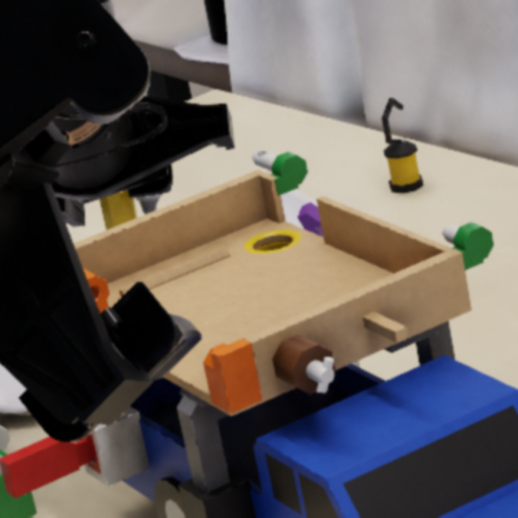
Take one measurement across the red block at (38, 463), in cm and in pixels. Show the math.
Real size ≈ 4.5 cm
Edges: (4, 479), (90, 441)
Apparent size = √((90 − 4)² + (479 − 441)²) = 94 px
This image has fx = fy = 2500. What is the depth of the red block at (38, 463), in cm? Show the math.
Distance from the camera = focal length × real size / apparent size = 2500 × 4.5 / 94 = 119.7 cm
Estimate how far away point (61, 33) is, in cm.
73.5
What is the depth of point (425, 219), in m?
1.479
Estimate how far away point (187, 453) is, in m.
1.077
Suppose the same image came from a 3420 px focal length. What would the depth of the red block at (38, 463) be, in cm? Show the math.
Distance from the camera = focal length × real size / apparent size = 3420 × 4.5 / 94 = 163.7 cm
